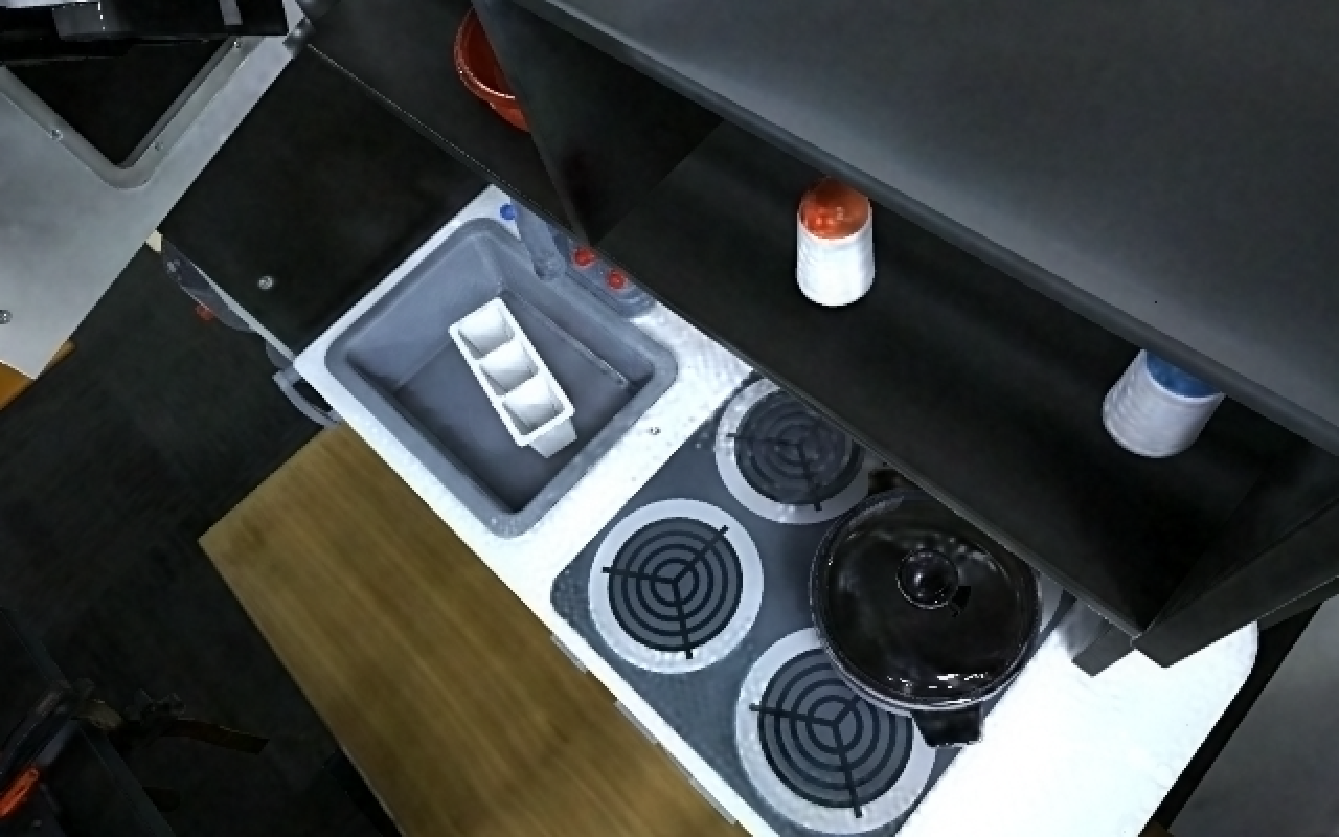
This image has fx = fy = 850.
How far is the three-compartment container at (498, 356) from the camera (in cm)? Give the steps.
Actual size ≈ 13.6 cm
Opposite edges: (471, 314), (560, 447)
Size in pixels = √((560 − 471)² + (447 − 314)²) = 160 px
Depth = focal length × actual size ÷ size in pixels = 850 × 13.6 ÷ 160 = 72.2 cm
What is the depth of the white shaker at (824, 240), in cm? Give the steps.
Actual size ≈ 3.1 cm
Opposite edges: (797, 240), (872, 240)
Size in pixels = 872 − 797 = 75 px
Depth = focal length × actual size ÷ size in pixels = 850 × 3.1 ÷ 75 = 35.1 cm
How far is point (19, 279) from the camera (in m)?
0.438
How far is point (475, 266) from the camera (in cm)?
74.6
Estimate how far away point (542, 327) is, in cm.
75.6
